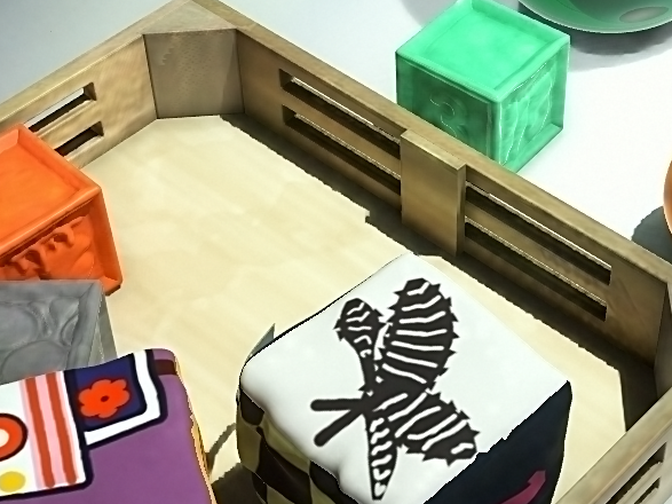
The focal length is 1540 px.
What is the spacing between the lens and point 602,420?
0.569 meters

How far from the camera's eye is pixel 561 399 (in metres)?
0.484

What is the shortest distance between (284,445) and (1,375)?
110 mm

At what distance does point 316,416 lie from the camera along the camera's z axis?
1.576ft

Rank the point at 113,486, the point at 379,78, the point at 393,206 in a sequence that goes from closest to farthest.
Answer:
1. the point at 113,486
2. the point at 393,206
3. the point at 379,78

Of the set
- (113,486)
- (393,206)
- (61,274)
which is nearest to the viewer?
(113,486)

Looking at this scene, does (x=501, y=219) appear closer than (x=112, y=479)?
No

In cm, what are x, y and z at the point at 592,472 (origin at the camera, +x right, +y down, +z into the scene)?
(8.3, 7.1, 49.3)

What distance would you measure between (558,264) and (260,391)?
0.155 m

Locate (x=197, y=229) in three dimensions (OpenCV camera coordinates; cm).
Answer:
(-5.8, -0.9, 64.9)

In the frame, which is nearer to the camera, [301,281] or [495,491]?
[495,491]

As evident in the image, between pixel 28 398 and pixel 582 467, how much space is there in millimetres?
200

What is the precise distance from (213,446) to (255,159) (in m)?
0.156

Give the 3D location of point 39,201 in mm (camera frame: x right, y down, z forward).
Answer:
(-113, -19, 589)

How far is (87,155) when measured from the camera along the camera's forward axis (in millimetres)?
677

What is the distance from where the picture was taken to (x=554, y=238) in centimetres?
59.4

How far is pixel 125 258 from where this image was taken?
0.639 m

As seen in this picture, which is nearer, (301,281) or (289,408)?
(289,408)

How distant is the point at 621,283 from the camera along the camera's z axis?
22.41 inches

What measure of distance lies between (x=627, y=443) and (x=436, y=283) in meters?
0.082

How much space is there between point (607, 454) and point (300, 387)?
4.04 inches

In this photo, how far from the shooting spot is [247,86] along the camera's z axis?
2.245ft

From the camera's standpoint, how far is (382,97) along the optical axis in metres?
0.628
